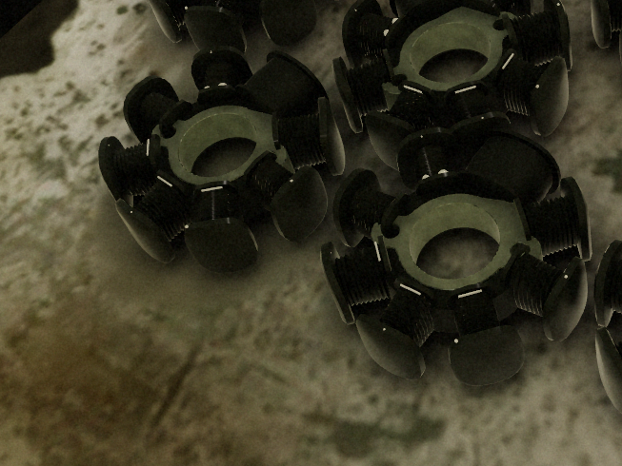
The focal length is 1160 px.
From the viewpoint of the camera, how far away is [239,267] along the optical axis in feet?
1.316

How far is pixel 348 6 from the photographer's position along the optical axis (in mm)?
468

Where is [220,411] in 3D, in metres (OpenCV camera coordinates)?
(-0.029, 0.057, 0.375)

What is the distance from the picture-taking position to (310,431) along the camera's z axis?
1.191ft

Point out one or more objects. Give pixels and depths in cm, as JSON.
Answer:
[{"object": "black hub", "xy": [290, 10], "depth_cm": 44.8}]

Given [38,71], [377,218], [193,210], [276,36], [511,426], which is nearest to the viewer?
[511,426]

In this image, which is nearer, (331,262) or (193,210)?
(331,262)

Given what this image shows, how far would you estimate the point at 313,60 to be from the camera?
0.455m

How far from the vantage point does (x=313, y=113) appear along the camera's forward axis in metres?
0.424

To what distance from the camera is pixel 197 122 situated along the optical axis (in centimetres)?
42.1

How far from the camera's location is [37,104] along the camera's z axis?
0.478 metres

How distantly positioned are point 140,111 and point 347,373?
131 millimetres

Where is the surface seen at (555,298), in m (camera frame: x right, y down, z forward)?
(0.071, 0.019, 0.338)

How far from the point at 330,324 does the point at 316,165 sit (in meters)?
0.068

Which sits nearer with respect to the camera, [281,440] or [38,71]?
[281,440]

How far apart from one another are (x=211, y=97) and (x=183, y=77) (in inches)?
1.85

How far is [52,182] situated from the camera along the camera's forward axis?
1.478 ft

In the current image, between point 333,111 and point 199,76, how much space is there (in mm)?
52
